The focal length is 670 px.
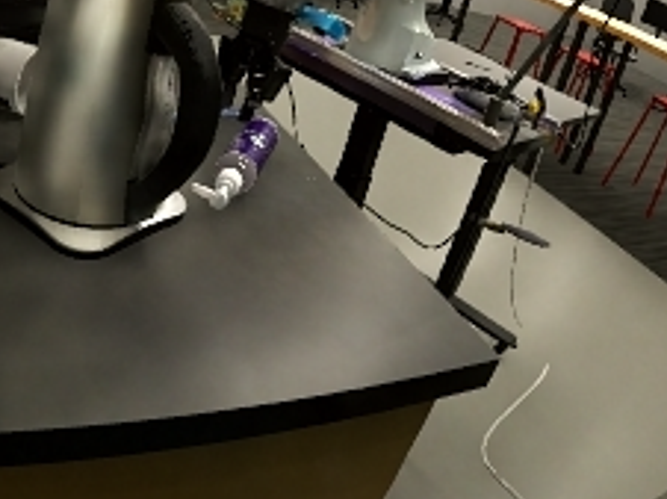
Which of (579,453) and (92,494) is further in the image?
(579,453)

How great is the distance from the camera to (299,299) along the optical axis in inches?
24.37

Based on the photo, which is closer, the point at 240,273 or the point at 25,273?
the point at 25,273

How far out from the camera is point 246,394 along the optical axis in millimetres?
495

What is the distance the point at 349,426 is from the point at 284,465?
2.69 inches

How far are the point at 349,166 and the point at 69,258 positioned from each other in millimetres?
916

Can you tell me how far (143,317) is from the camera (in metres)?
0.533

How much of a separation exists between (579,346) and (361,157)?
54.14 inches

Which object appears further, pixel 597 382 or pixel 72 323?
pixel 597 382

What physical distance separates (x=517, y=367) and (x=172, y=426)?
1.838 metres

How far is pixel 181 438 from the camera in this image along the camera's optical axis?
47.2 centimetres

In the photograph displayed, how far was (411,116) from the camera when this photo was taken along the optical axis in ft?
3.784

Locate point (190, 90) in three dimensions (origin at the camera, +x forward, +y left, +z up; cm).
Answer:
(50.5, 11.2, 12.2)

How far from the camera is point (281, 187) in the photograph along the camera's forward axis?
805 mm

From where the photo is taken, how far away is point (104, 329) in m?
0.506

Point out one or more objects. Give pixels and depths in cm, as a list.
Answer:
- silver electric kettle (122,163): 56.6 cm

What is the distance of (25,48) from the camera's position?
0.723 meters

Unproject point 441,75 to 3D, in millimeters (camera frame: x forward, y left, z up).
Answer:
(1316, -219, 350)
